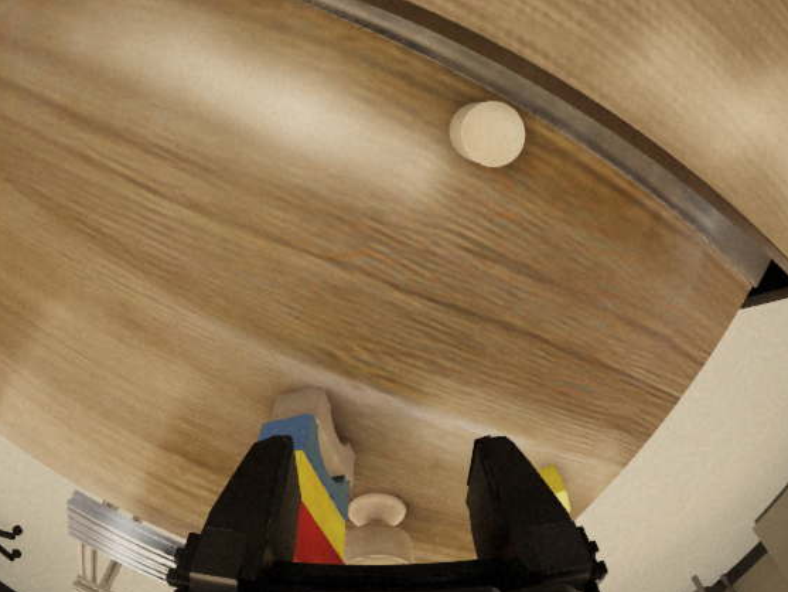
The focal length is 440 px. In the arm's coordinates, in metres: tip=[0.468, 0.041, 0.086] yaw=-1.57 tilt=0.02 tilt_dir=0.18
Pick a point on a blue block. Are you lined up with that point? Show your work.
Blue block: pixel (302, 441)
Where the gripper would land: (379, 301)
Gap right in the image ~ -0.038 m
Gap up in the image ~ -0.052 m
Image right, in the arm's axes = (cos(yaw), sin(yaw)) = (cos(-1.57), sin(-1.57)) = (0.001, -1.000)
Image up, in the arm's axes = (-sin(yaw), cos(yaw)) = (1.000, 0.001)
Move = gap right * image right + gap up * image up = -0.038 * (0.001, -1.000) + (-0.052) * (1.000, 0.001) = (-0.052, 0.038) m
New position = tip + move = (0.468, 0.041) + (-0.052, 0.038) = (0.416, 0.079) m
Length of the move = sqrt((-0.052)**2 + 0.038**2) = 0.064 m
Lined up (within 0.02 m)? 0.064 >= 0.02, so no
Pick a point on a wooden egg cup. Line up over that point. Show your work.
Wooden egg cup: pixel (382, 533)
Where the gripper would land: (379, 301)
Gap right in the image ~ 0.003 m
Gap up in the image ~ -0.145 m
Image right, in the arm's axes = (cos(yaw), sin(yaw)) = (cos(-1.57), sin(-1.57)) = (0.001, -1.000)
Image up, in the arm's axes = (-sin(yaw), cos(yaw)) = (1.000, 0.001)
Move = gap right * image right + gap up * image up = 0.003 * (0.001, -1.000) + (-0.145) * (1.000, 0.001) = (-0.145, -0.003) m
New position = tip + move = (0.468, 0.041) + (-0.145, -0.003) = (0.323, 0.038) m
Length of the move = sqrt((-0.145)**2 + (-0.003)**2) = 0.145 m
Lined up to begin with (within 0.02 m)? 0.145 >= 0.02, so no
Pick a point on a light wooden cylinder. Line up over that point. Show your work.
Light wooden cylinder: pixel (495, 146)
Where the gripper would land: (379, 301)
Gap right in the image ~ 0.050 m
Gap up in the image ~ 0.085 m
Image right, in the arm's axes = (cos(yaw), sin(yaw)) = (cos(-1.57), sin(-1.57)) = (0.001, -1.000)
Image up, in the arm's axes = (-sin(yaw), cos(yaw)) = (1.000, 0.001)
Move = gap right * image right + gap up * image up = 0.050 * (0.001, -1.000) + 0.085 * (1.000, 0.001) = (0.085, -0.050) m
New position = tip + move = (0.468, 0.041) + (0.085, -0.050) = (0.553, -0.009) m
Length of the move = sqrt(0.085**2 + (-0.050)**2) = 0.099 m
Lined up to begin with (within 0.02 m)? 0.099 >= 0.02, so no
